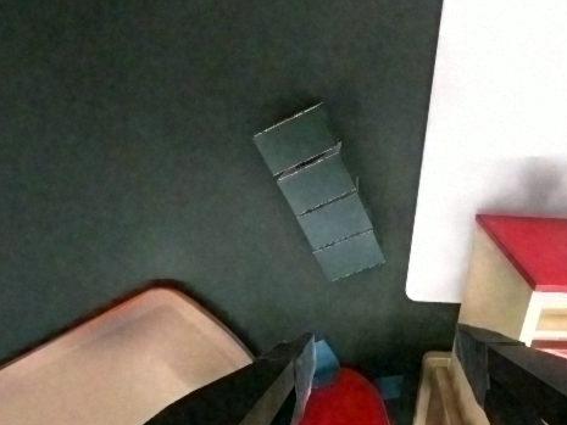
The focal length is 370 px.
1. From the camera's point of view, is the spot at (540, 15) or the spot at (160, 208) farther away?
spot at (160, 208)
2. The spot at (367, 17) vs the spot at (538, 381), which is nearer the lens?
spot at (538, 381)
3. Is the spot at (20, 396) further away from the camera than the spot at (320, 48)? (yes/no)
yes
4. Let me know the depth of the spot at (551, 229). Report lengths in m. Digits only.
0.180
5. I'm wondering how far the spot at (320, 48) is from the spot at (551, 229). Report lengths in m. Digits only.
0.163
